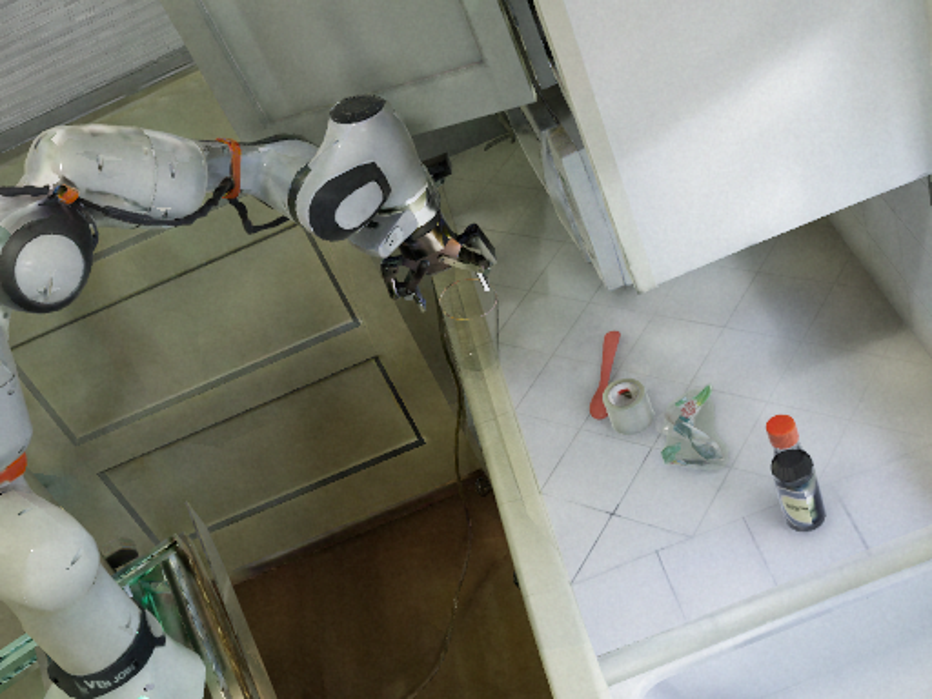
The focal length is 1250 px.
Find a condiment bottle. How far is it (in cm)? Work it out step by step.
Location: (792, 483)
Endpoints: (777, 493), (818, 482)
Apparent size = sqrt((818 - 777)**2 + (493 - 482)**2) = 42 px
True size ~ 4.6 cm
Depth = focal length * true size / apparent size = 1250 * 4.6 / 42 = 136.9 cm
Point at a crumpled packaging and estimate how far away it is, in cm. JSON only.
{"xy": [687, 452], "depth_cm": 153.6}
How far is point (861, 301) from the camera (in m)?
1.621
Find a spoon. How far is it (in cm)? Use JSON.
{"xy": [608, 344], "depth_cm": 171.5}
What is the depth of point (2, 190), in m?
1.199
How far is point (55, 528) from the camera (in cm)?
129.0
